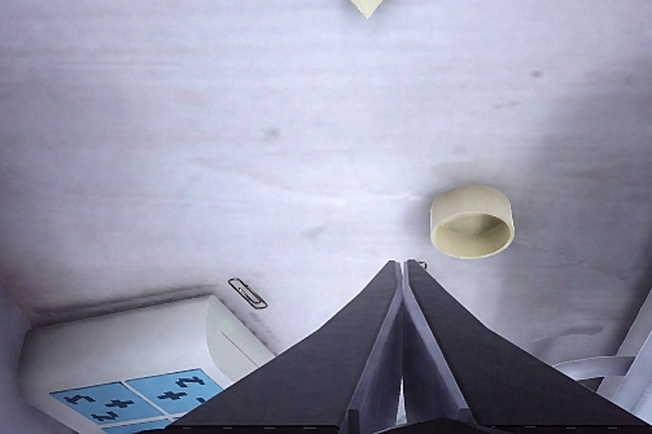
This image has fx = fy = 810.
Prompt: How would you describe where the spot at pixel x=35, y=378 is, relative to the fingers, on all three gripper axes?
Response: 15.8 cm left, 14.7 cm down and 12.9 cm forward

Prompt: Where does the pale yellow short cylinder located at x=462, y=213 sit laterally compared with the fingertips?
Response: 2.4 cm right

Prompt: Tell me which way, left or right, the TCP should go for the spot at pixel x=616, y=198.
Response: Right

Prompt: How much further along its pointing direction must the tool tip go to reach the level of the spot at pixel x=616, y=198?
Response: ~11.6 cm

Prompt: Report the distance the pale yellow short cylinder located at x=462, y=213 lies ahead of the fingertips along the gripper's heading.
Response: ~10.1 cm

